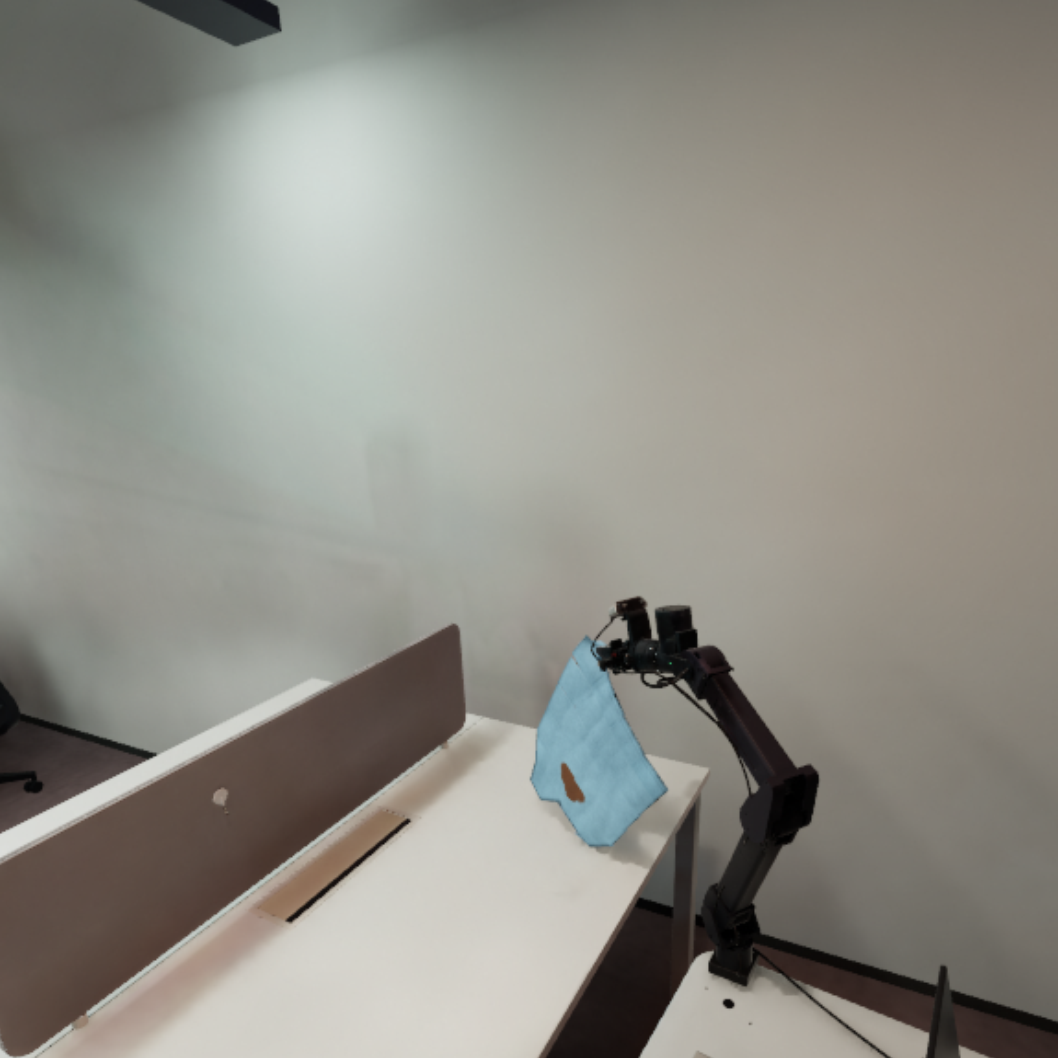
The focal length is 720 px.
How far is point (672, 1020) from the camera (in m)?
1.145
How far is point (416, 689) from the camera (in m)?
1.838
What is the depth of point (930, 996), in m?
2.075
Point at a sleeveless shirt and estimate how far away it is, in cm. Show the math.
Pixel: (593, 770)
Edges: (556, 684), (621, 837)
Size in pixels = √((621 - 556)² + (837 - 684)²) = 166 px
Actual size ≈ 33.6 cm
Depth = focal length × actual size / size in pixels = 720 × 33.6 / 166 = 145.7 cm
